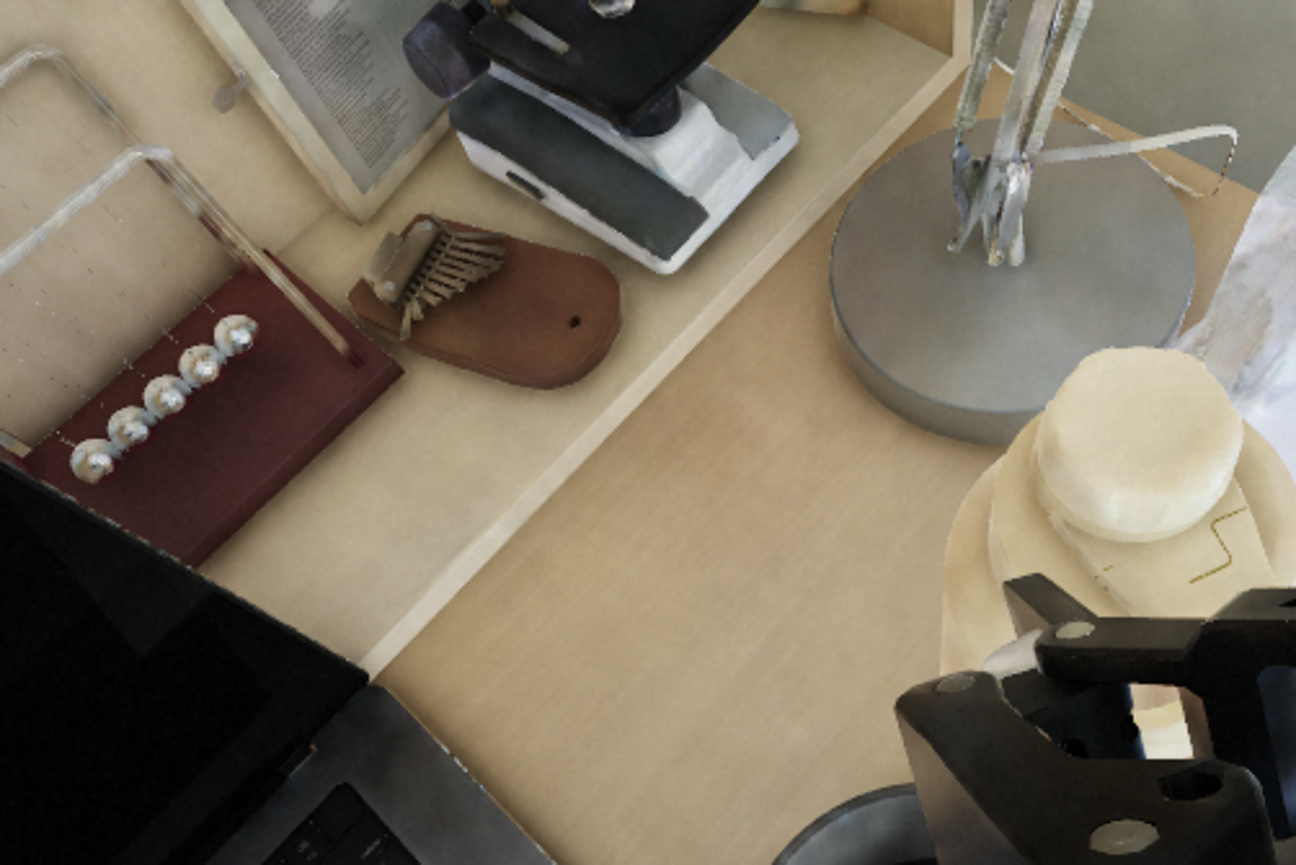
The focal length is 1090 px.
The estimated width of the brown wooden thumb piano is 7 cm.
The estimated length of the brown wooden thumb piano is 14 cm.
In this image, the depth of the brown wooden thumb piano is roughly 56 cm.
